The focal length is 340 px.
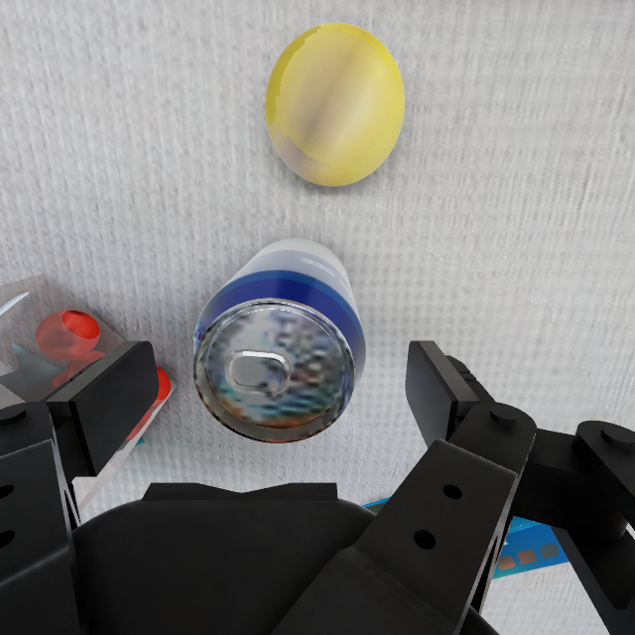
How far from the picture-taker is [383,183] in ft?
0.647

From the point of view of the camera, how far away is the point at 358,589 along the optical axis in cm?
3.3

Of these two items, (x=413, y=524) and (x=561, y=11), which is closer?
(x=413, y=524)

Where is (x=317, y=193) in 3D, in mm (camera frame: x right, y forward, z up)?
(0, 199, 72)

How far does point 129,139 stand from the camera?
0.190 meters

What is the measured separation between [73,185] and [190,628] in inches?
9.17

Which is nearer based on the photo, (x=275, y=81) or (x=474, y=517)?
(x=474, y=517)

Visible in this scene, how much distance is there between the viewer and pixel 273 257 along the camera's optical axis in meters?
0.145

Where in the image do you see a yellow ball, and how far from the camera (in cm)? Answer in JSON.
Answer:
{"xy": [351, 86], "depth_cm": 12.9}

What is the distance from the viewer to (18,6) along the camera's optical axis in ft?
0.556

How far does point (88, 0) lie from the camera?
0.169 metres

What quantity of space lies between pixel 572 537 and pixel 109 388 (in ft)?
0.361

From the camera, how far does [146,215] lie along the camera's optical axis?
20.4 cm

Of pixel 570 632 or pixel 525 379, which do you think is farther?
pixel 570 632

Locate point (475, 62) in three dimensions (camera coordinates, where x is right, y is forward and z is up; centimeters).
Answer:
(8.2, 17.8, 13.3)

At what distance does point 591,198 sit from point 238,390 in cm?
22.5

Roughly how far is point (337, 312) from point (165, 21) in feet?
0.582

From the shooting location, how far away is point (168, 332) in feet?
0.753
